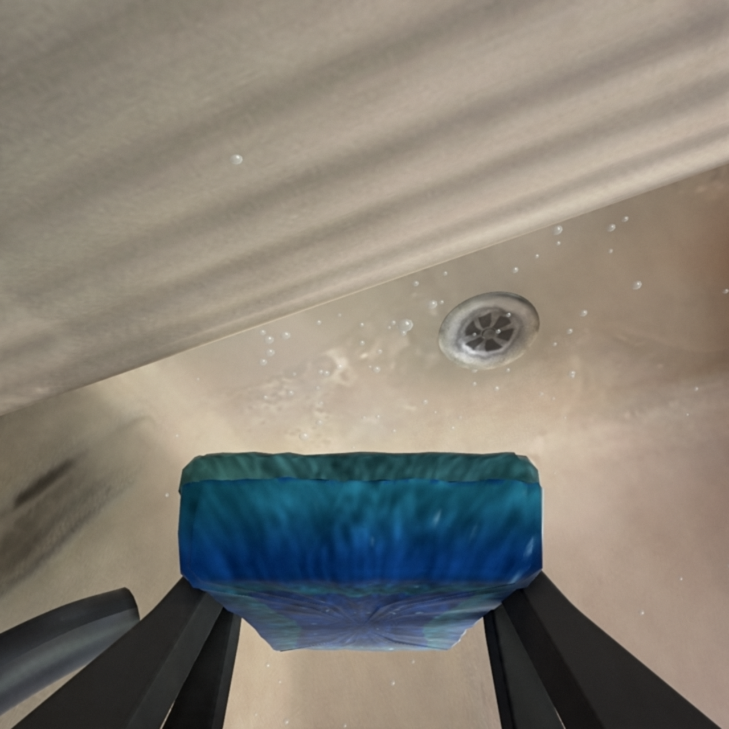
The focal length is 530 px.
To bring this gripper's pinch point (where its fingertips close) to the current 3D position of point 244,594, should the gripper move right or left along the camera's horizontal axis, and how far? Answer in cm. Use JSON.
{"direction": "left", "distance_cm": 2.1}

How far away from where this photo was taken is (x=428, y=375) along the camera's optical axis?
39.3 cm

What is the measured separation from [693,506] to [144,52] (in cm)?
40.8

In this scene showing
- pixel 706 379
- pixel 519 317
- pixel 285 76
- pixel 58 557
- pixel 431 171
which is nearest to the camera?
pixel 285 76

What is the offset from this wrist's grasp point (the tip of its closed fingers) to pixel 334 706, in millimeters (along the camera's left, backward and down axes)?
(20, -238, 192)

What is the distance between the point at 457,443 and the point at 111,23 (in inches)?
15.65

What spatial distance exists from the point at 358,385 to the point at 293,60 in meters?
0.324

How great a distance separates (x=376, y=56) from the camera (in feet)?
0.260

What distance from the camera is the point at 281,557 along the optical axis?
8.9 cm

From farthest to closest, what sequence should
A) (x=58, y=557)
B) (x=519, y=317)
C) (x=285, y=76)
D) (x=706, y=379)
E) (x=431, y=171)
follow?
(x=706, y=379) > (x=519, y=317) > (x=58, y=557) > (x=431, y=171) > (x=285, y=76)

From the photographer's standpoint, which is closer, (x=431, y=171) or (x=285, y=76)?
(x=285, y=76)

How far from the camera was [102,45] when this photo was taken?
69 mm

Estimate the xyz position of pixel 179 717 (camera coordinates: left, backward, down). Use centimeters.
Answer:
(3.6, -10.3, 6.8)

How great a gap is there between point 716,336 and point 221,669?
389 mm

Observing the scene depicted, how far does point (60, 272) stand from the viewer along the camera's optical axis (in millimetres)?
112

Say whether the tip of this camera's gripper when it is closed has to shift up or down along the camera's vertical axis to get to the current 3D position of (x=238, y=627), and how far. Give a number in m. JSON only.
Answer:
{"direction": "down", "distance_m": 0.018}

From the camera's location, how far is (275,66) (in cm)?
7.7

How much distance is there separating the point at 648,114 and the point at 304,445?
36.3 centimetres

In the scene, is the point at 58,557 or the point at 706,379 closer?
the point at 58,557

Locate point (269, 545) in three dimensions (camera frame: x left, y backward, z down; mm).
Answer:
(16, -90, 30)

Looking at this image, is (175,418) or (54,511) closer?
(54,511)

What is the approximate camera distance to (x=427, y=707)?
34.4 centimetres

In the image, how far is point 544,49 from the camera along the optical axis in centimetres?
8.4

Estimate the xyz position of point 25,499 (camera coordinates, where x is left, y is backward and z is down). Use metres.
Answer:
(0.167, -0.263, 0.066)

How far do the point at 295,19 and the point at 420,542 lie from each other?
0.080 metres

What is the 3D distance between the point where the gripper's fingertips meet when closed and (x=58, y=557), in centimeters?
22.1

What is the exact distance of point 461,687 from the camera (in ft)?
1.129
